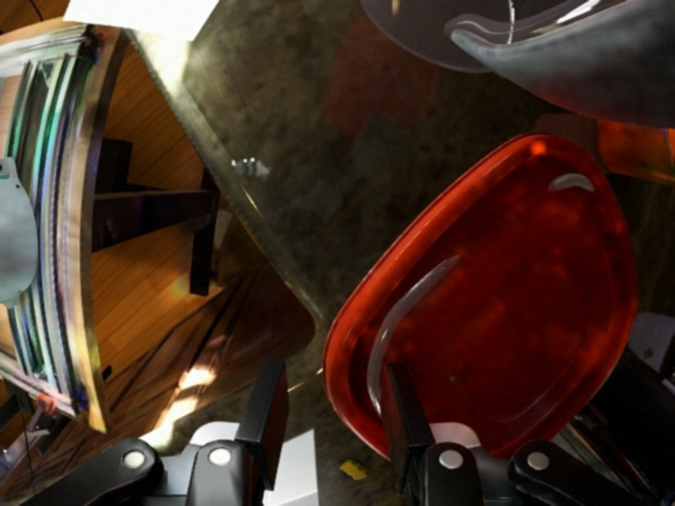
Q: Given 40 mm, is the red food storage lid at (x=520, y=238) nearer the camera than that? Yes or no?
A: No
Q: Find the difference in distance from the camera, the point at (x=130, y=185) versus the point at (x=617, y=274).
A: That's about 777 mm.
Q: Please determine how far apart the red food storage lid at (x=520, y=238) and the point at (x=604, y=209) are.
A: About 59 mm, straight-line.
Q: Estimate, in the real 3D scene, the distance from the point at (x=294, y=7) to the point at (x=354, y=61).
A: Around 56 mm.
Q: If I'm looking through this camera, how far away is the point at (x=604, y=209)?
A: About 101 mm.
